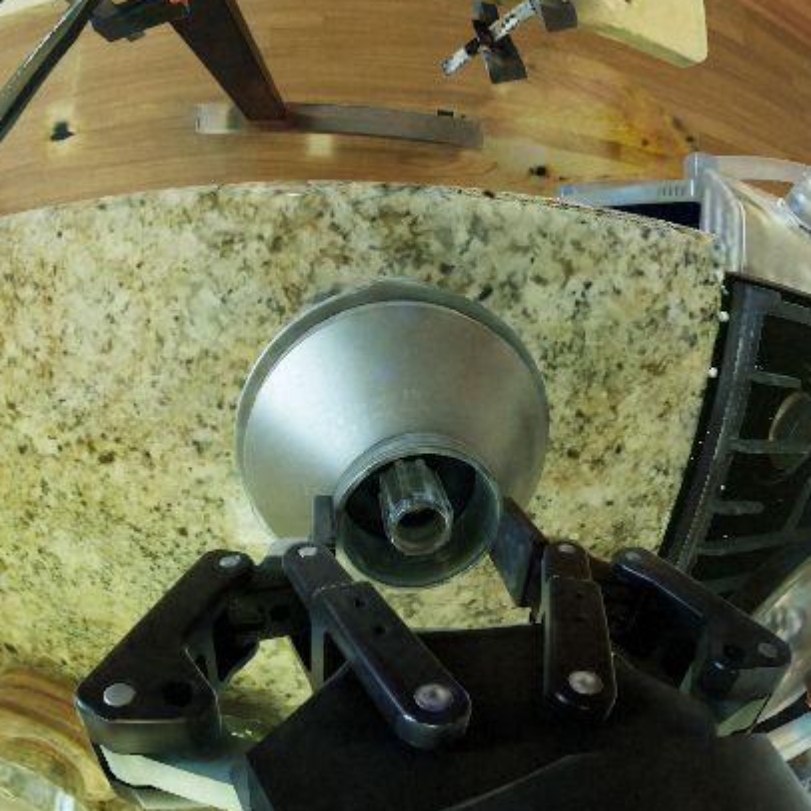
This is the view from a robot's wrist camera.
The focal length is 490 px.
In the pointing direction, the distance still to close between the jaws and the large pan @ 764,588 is 4 in.
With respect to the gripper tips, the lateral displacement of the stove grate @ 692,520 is 11 in to the right.
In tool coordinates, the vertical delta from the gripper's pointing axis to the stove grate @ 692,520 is 3 in down.
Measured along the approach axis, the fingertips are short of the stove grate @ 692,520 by 6 in.
